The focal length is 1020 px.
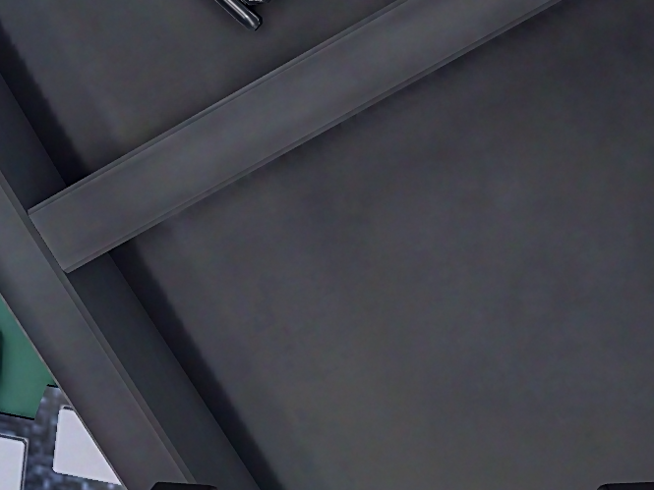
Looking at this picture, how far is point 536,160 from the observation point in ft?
0.660

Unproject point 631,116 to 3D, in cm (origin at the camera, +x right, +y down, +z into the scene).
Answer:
(6.0, -2.6, 19.6)

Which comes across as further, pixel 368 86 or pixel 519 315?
pixel 519 315

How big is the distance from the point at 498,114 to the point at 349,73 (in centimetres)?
3.7

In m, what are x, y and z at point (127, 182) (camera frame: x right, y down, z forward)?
(-0.036, -0.012, 0.190)

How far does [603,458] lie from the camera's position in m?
0.215

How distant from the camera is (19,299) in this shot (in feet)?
0.647

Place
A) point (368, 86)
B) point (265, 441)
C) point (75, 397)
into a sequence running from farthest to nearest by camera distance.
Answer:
point (265, 441), point (75, 397), point (368, 86)

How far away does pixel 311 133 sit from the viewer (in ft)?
0.599

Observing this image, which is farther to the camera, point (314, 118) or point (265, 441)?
point (265, 441)

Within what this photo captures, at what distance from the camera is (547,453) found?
217 millimetres

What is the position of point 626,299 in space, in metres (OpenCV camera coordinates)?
(0.062, 0.011, 0.206)

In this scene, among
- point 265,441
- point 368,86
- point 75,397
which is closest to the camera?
point 368,86

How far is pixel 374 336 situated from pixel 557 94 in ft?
0.207

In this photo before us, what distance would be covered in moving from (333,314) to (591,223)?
5.7 centimetres

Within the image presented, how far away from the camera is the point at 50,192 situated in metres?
0.208

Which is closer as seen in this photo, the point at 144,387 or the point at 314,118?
the point at 314,118

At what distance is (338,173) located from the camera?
20.8 cm

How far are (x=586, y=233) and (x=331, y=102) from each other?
0.201 feet

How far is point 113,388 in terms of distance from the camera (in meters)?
0.199

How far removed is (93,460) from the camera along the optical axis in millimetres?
239

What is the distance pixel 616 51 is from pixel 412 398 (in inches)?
3.30

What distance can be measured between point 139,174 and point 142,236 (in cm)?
3.0
